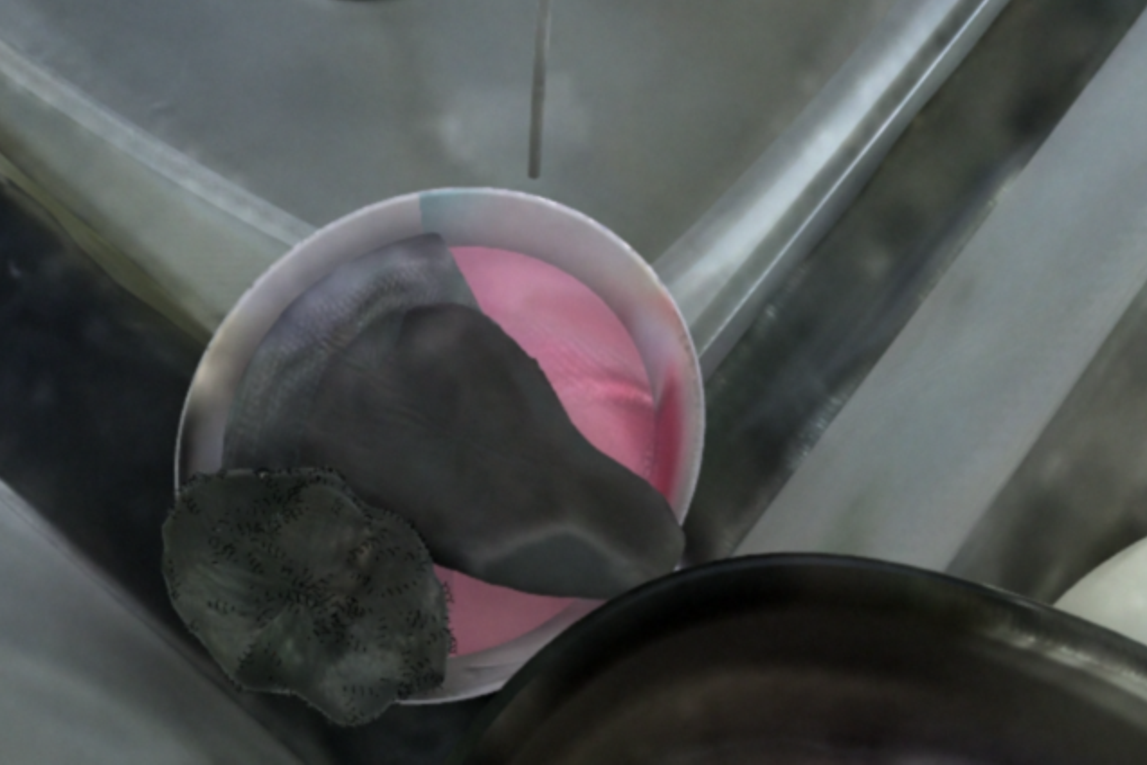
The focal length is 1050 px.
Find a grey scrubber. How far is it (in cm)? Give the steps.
Location: (251, 537)
Edges: (171, 602), (450, 592)
Apparent size = √((450 − 171)² + (602 − 592)²) = 279 px
Physical size ≈ 5.7 cm
Depth = focal length × physical size / apparent size = 1050 × 5.7 / 279 = 21.5 cm
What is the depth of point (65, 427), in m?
0.31
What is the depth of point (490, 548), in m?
0.23
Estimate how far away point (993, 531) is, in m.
0.15
